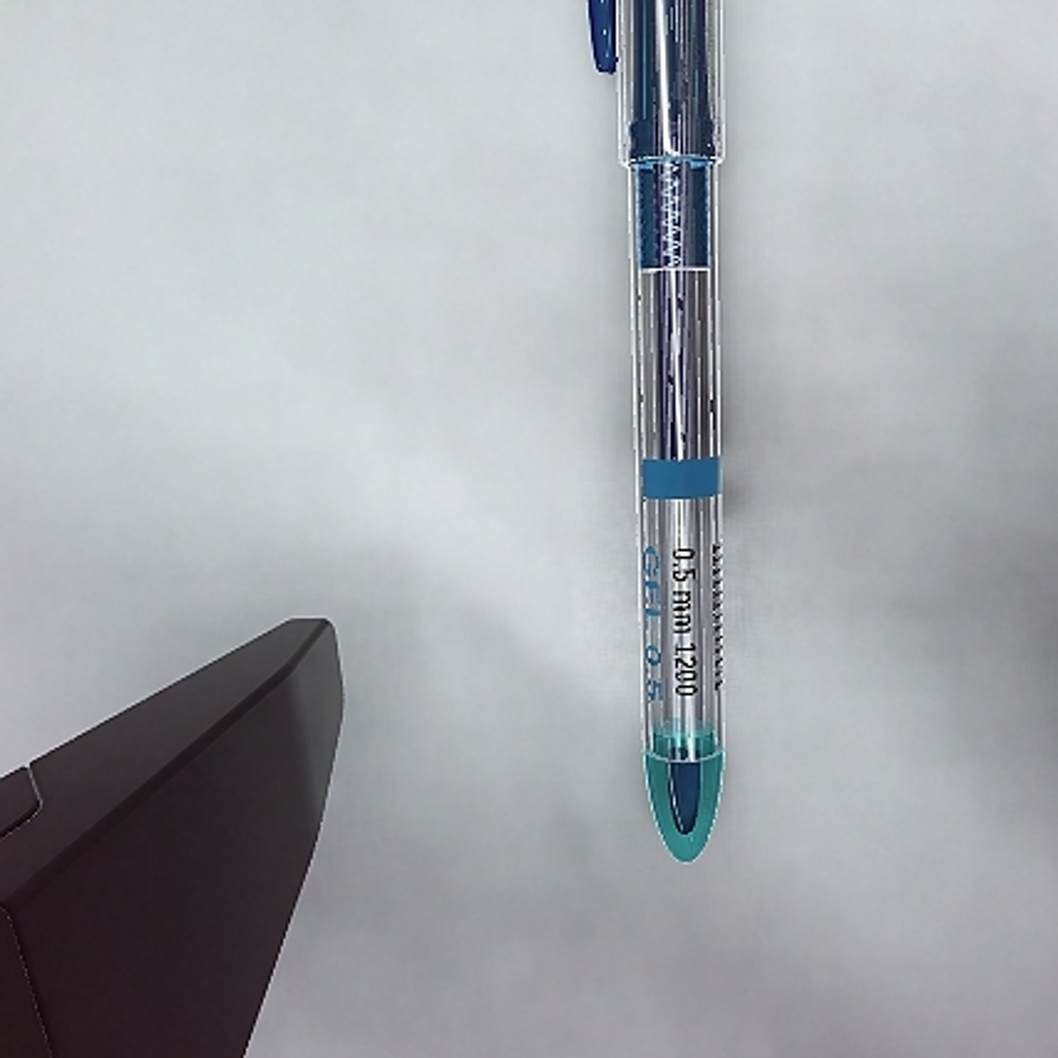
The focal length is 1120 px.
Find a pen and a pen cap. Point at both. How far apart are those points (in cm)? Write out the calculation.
Pen: pixel (686, 314), depth ≈ 12.7 cm
Pen cap: pixel (661, 63), depth ≈ 12.1 cm
Offset in the image plane ≈ 2.6 cm
Depth offset = 12.7 - 12.1 = 0.6 cm
Distance = √(offset in the image plane² + depth offset²) = √(2.6² + 0.6²) = 2.7 cm
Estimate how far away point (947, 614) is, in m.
0.14
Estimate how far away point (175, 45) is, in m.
0.13
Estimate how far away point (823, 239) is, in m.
0.14
